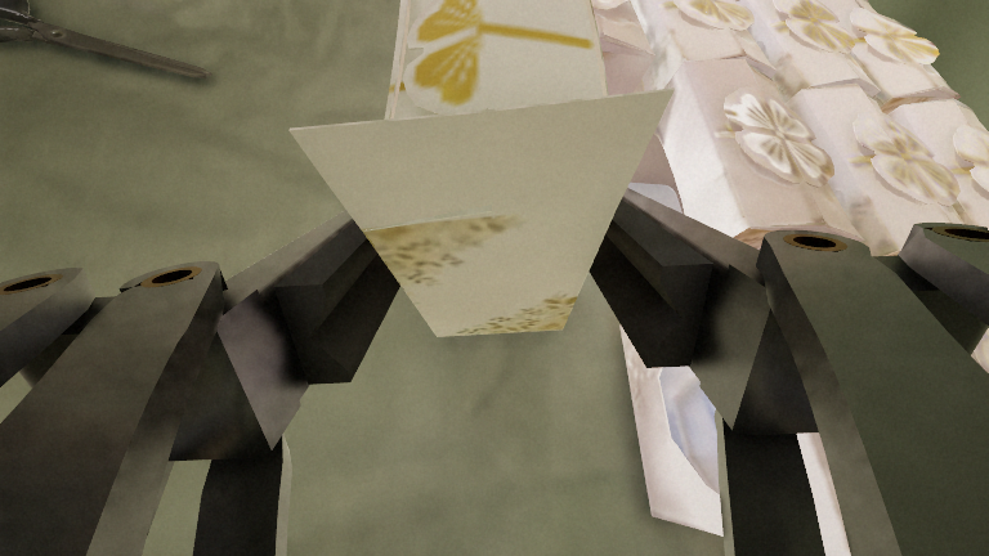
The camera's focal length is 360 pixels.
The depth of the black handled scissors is 196 millimeters.
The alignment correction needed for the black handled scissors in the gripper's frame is 256 millimeters to the left and 80 millimeters up.
